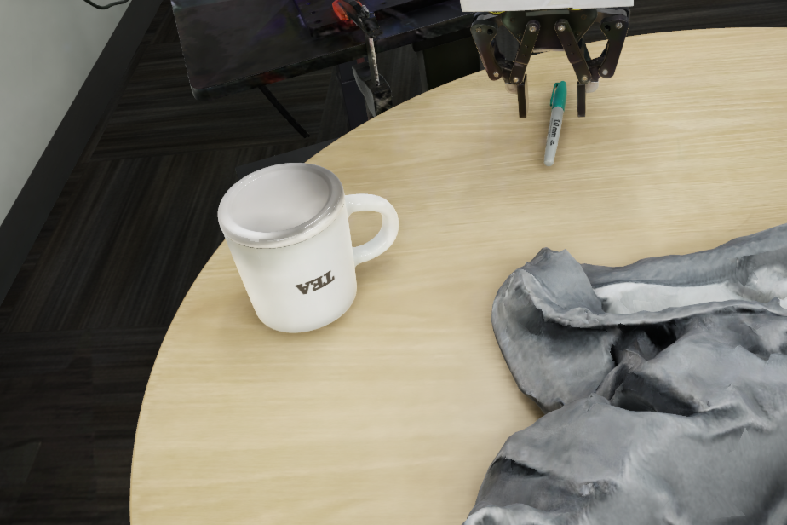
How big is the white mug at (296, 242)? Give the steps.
True size ≈ 12.7 cm
Edge pixels: (225, 194), (356, 283)
Size in the image = √((356 - 225)² + (283 - 194)²) = 158 px
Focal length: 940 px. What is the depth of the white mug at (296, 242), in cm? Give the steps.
Distance = focal length · true size / size in the image = 940 · 12.7 / 158 = 75.6 cm
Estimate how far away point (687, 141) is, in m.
0.858
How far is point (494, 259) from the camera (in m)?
0.781
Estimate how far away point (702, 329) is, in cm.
59.4
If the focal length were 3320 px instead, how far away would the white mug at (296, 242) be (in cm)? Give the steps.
Distance = focal length · true size / size in the image = 3320 · 12.7 / 158 = 266.9 cm
